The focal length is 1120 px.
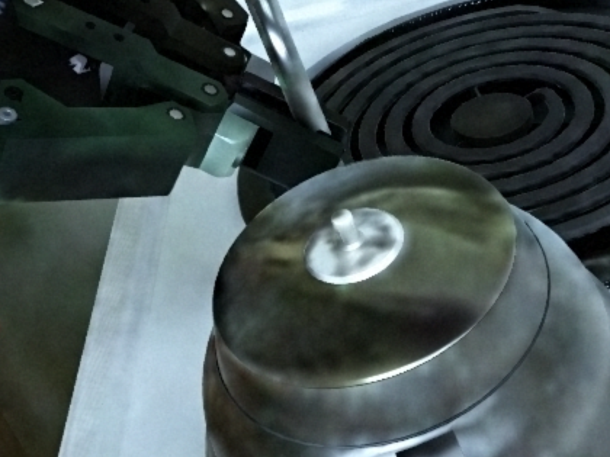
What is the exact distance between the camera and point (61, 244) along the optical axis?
945 millimetres

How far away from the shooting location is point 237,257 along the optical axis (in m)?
0.247

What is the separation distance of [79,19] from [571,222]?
0.652 feet

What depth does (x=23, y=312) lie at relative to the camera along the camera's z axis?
39.09 inches

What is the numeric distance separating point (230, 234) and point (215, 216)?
1.7cm

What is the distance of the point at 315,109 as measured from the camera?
33.5 cm

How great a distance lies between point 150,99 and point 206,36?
0.086 feet

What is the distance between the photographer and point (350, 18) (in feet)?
2.016

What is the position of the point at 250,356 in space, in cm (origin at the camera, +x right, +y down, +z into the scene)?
(-1.1, 2.6, 22.5)

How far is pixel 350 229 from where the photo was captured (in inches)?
8.96

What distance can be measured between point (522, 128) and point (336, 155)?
16.7 cm

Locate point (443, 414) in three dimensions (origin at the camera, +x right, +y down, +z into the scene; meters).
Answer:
(0.026, 0.035, 0.215)

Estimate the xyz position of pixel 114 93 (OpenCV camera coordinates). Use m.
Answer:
(-0.057, -0.040, 0.328)

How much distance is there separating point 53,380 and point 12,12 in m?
0.771

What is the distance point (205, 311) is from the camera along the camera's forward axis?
45.0cm

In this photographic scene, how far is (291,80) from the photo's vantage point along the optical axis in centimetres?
32.7

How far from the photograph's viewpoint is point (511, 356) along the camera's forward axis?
0.219 meters
